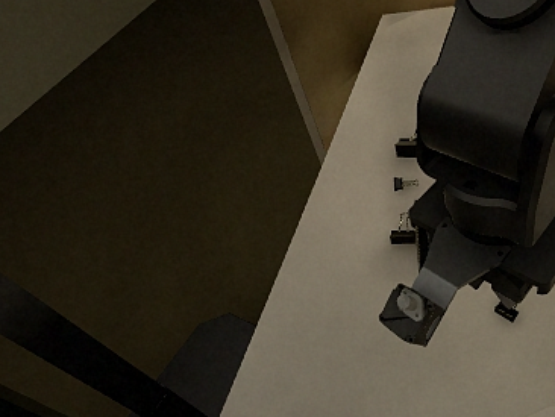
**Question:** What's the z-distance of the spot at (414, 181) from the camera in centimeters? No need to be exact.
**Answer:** 54 cm

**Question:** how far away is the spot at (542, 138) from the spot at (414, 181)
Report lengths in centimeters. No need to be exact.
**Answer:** 36 cm

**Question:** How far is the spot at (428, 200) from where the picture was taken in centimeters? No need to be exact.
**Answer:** 29 cm

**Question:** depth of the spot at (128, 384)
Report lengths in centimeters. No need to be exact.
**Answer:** 66 cm

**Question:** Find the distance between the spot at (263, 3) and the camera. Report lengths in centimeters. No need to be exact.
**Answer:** 98 cm

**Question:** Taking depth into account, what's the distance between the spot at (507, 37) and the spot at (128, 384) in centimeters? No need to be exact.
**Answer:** 65 cm

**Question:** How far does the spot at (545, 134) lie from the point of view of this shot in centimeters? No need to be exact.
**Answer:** 18 cm

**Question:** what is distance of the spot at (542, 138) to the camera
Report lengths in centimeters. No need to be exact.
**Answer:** 18 cm

